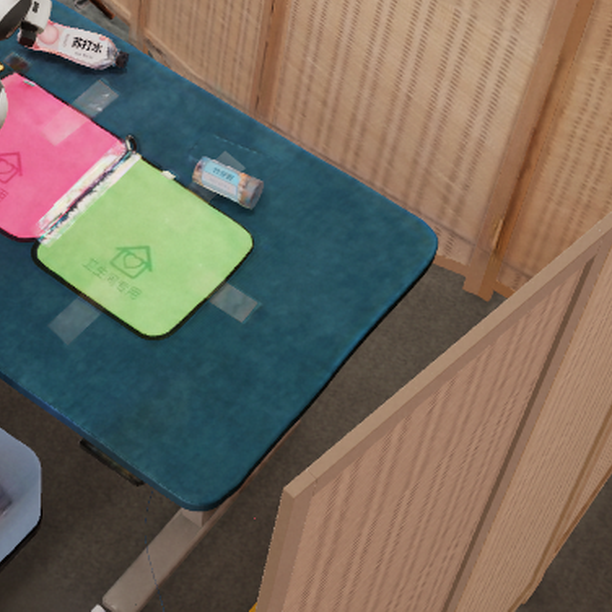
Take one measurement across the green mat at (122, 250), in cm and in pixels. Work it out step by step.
Real size ~ 36.2 cm
Opposite edges: (40, 270), (240, 224)
Apparent size = sqrt((240 - 40)**2 + (270 - 224)**2) = 205 px
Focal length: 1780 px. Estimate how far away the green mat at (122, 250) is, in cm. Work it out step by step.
Depth = focal length * real size / apparent size = 1780 * 36.2 / 205 = 314.3 cm
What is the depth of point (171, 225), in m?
3.108
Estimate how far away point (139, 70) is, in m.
3.343
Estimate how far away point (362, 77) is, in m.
3.631
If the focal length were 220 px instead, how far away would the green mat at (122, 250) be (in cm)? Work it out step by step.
Depth = focal length * real size / apparent size = 220 * 36.2 / 205 = 38.8 cm
